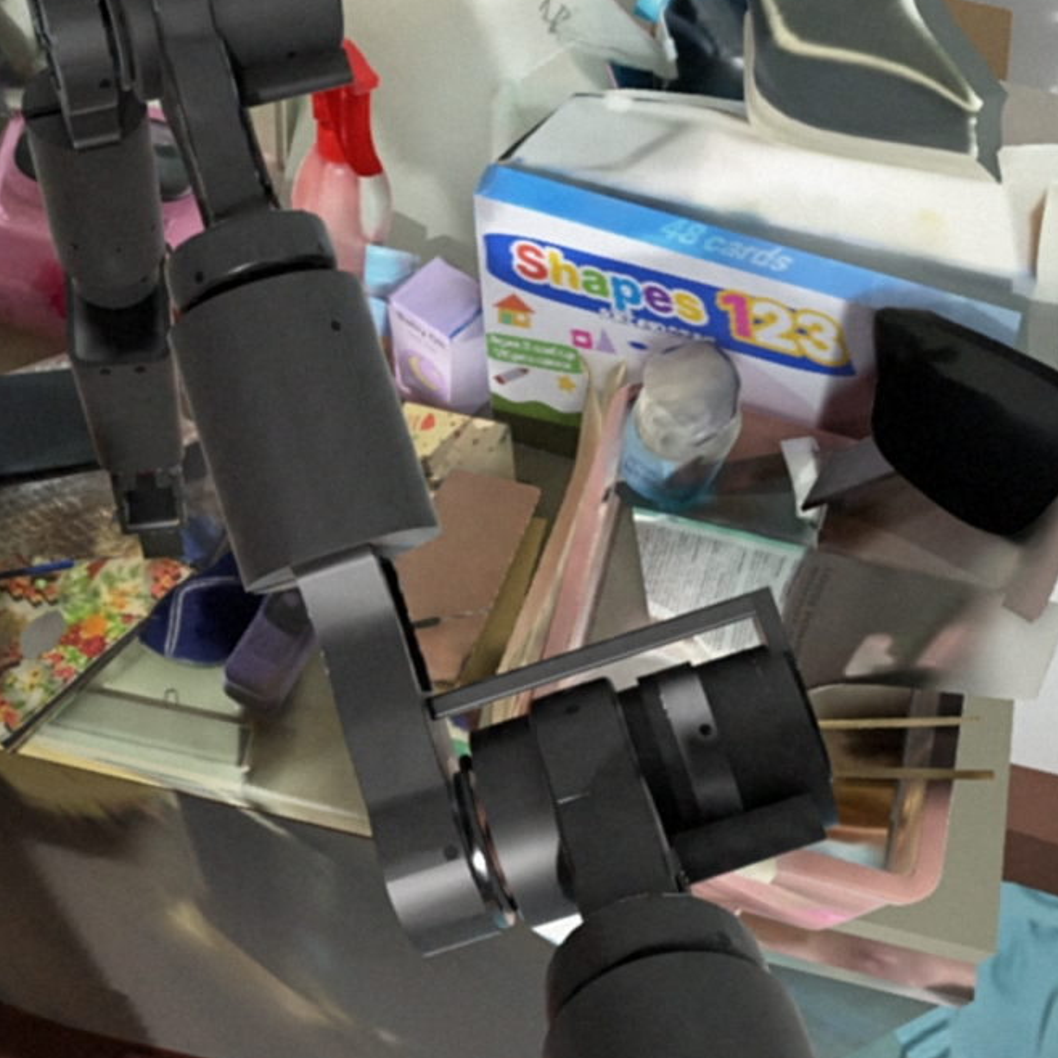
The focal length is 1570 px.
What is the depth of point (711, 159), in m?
0.803
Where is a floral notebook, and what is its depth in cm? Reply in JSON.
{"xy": [8, 676], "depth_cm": 89.8}
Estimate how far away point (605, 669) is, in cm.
78.6
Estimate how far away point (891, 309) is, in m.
0.748
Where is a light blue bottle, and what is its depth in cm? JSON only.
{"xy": [655, 475], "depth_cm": 83.7}
